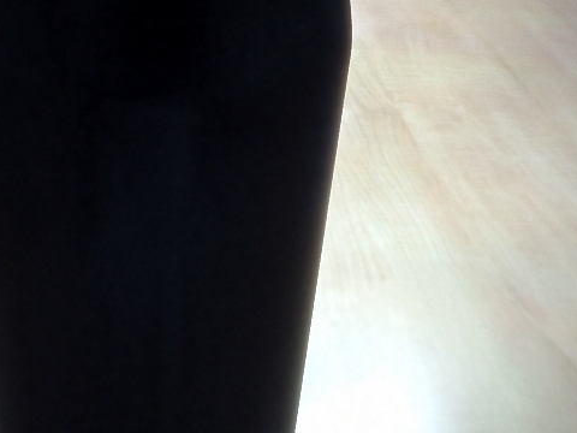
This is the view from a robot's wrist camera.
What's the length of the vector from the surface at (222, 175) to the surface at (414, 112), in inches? ~16.7 inches
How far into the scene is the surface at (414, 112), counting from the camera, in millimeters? ~535 millimeters
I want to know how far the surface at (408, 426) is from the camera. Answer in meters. ~0.300 meters
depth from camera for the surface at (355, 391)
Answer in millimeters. ~312 millimeters
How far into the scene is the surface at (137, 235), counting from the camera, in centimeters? ~12.6 centimeters
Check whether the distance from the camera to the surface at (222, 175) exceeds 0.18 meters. no
